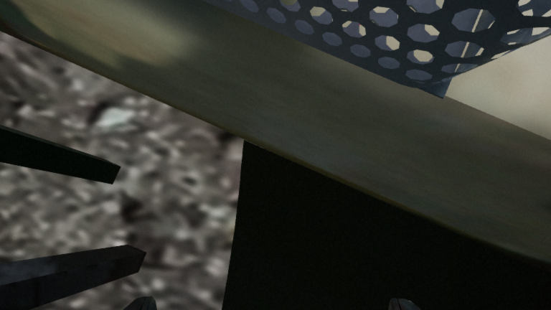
Operator: How far does the camera sit from the grey plastic laundry basket seen at (x=448, y=46)? Report lengths in centimeters.
Robot: 33 cm
Operator: How far away does point (x=458, y=34) sit from the point where this was shot? Report lengths in centimeters.
Robot: 21 cm
Operator: How far does point (x=44, y=279) lie from the point of view of this shot? Report lengths in centimeters.
Robot: 60 cm
Operator: What's the difference between how far point (x=240, y=9) is and how far point (x=437, y=53) is from the camera? Report lengths in centimeters.
Robot: 8 cm
